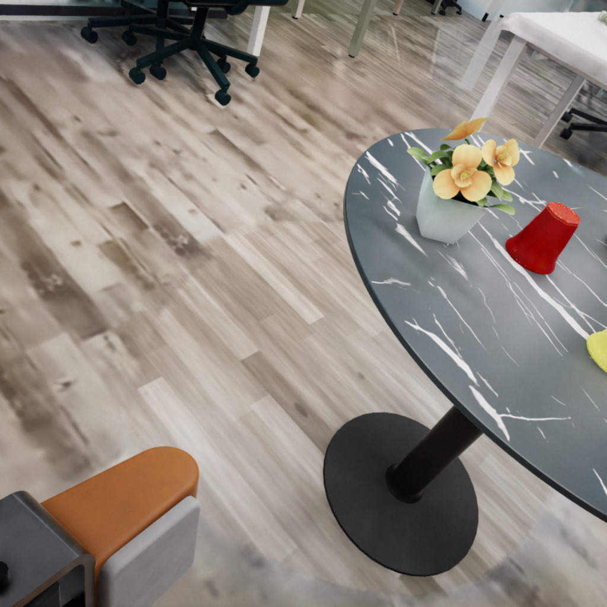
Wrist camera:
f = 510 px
Which of the spot at (277, 319) and the red plastic cup seen at (543, 233) is the camera farther from? Answer in a sentence. The spot at (277, 319) is further.
How far away from the viewer does the spot at (229, 418) sit? Answer in a sentence. It's 1208 mm away.
How far into the scene is the spot at (24, 297), counting from the camera? Answer in a sentence. I'd say 1269 mm.
what is distance of the white pot seen at (453, 205) to the camera
Answer in a sentence. I'd estimate 619 mm.
Tell me the distance from the camera to the spot at (254, 594). Answer in a sentence. Its depth is about 968 mm.
For the log: distance between the red plastic cup seen at (543, 233) and the spot at (254, 594)? Tell me briefly. roughly 825 mm
Guess how far the spot at (566, 522) is from the lens. Tell me briefly. 1290 mm from the camera.
